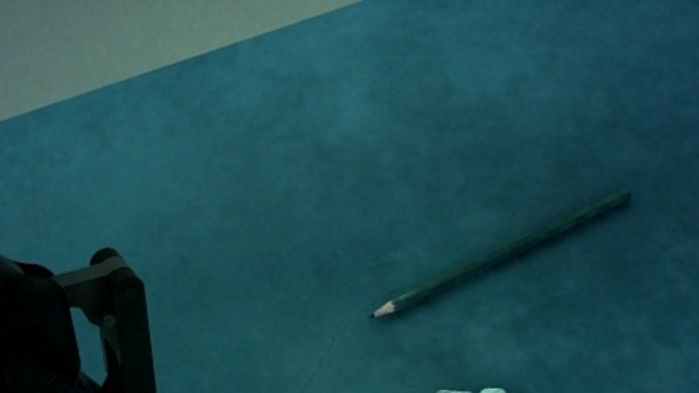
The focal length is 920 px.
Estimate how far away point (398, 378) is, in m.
0.504
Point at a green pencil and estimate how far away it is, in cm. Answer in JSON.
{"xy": [513, 249], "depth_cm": 53.5}
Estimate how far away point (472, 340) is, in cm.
51.2
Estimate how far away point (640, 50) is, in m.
0.619
